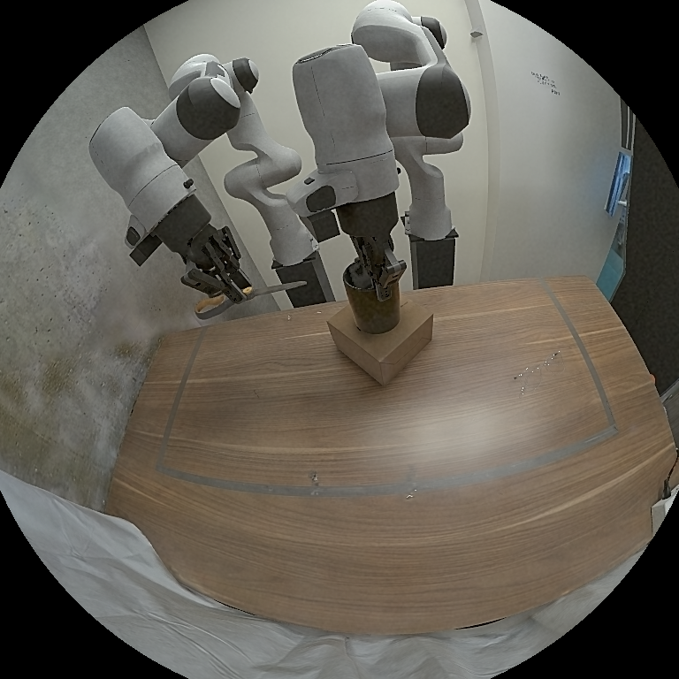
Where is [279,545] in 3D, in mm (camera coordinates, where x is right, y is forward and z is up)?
(-103, 334, -355)

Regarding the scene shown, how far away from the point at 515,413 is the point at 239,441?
1.811 ft

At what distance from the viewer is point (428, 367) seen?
1.612 ft

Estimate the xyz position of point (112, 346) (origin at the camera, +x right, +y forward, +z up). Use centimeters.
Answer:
(-70.7, 57.7, -2.1)

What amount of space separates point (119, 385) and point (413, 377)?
0.842 metres

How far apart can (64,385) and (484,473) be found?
38.68 inches

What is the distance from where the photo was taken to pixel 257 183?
2.104 ft

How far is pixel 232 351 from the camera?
662mm

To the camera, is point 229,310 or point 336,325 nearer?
point 336,325

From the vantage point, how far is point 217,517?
0.380m

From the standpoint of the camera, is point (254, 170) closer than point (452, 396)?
No

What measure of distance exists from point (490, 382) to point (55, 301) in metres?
1.080

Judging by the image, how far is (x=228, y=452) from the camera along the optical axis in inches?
18.59

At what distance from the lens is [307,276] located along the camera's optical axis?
2.960ft

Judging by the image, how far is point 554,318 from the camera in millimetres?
469

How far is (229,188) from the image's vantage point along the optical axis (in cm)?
63.7
